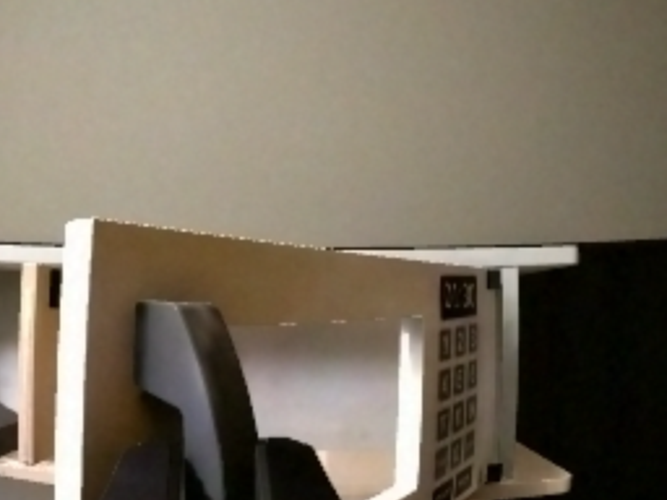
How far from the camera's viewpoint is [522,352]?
3.934 ft

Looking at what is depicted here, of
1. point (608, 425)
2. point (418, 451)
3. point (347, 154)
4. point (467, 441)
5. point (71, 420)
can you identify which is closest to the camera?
point (71, 420)

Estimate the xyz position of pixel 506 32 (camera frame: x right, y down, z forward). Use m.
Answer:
(0.571, -0.669, 1.787)

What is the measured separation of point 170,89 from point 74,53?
1.182 ft

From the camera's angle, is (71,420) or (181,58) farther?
(181,58)

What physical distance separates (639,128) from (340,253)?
1904 mm

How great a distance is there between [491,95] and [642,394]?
98.7cm

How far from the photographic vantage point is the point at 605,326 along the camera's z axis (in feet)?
3.83

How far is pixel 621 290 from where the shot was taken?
1204mm

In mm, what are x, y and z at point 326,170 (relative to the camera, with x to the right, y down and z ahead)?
(-18, -226, 1715)

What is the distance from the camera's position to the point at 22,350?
0.32m

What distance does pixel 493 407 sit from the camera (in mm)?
336

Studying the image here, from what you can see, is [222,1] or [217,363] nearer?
[217,363]

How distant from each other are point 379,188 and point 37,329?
144.0cm

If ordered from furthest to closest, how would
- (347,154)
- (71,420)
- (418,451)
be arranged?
1. (347,154)
2. (418,451)
3. (71,420)

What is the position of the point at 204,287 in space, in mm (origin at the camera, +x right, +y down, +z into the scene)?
(-33, 10, 150)

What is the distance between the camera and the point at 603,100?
1781mm

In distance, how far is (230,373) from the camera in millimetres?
125

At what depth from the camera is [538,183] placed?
1742 mm

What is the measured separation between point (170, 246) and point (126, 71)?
69.67 inches

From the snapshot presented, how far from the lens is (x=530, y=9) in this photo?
1.80 meters

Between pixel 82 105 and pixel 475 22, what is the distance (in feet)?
4.16
